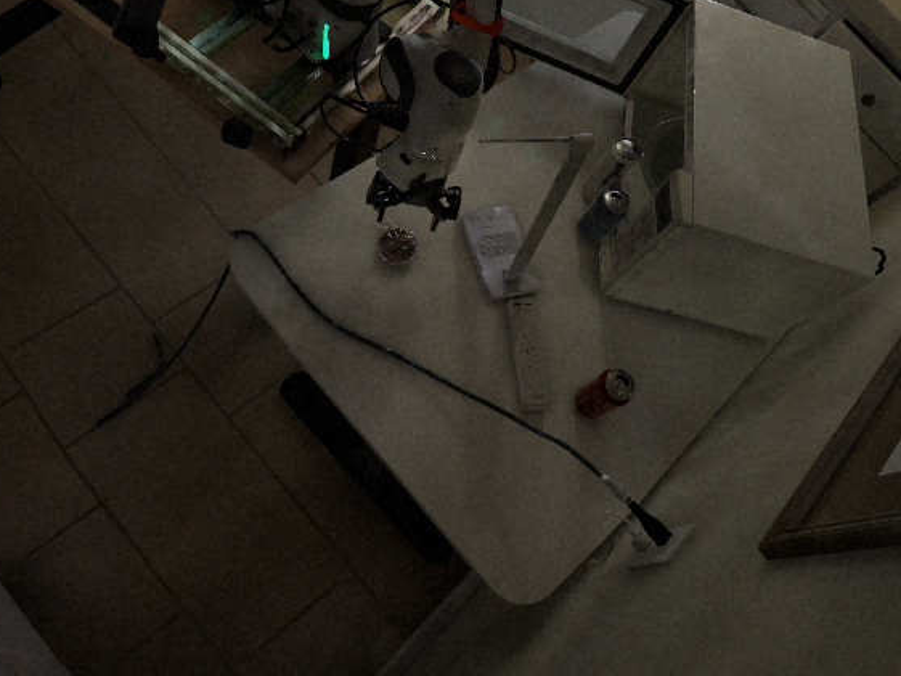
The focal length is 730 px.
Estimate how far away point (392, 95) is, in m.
1.04
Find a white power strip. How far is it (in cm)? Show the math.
Position in the image: (534, 386)
Edge pixels: (520, 299), (535, 409)
Span in pixels = sqrt((535 - 520)**2 + (409 - 299)**2) = 111 px
Real span ~ 20.4 cm
Depth = focal length * real span / span in pixels = 730 * 20.4 / 111 = 134.2 cm
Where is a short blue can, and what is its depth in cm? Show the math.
Position in the image: (595, 217)
Edge pixels: (583, 237), (624, 192)
Span in pixels = sqrt((624 - 583)**2 + (237 - 192)**2) = 61 px
Real span ~ 12.5 cm
Depth = focal length * real span / span in pixels = 730 * 12.5 / 61 = 149.6 cm
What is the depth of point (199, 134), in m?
2.14
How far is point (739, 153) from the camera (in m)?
1.26
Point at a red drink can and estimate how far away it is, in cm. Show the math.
Position in the image: (612, 395)
Edge pixels: (595, 377), (614, 411)
Span in pixels = sqrt((614 - 595)**2 + (411 - 377)**2) = 39 px
Real span ~ 6.5 cm
Depth = focal length * real span / span in pixels = 730 * 6.5 / 39 = 121.7 cm
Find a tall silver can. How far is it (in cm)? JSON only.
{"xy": [617, 154], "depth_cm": 138.7}
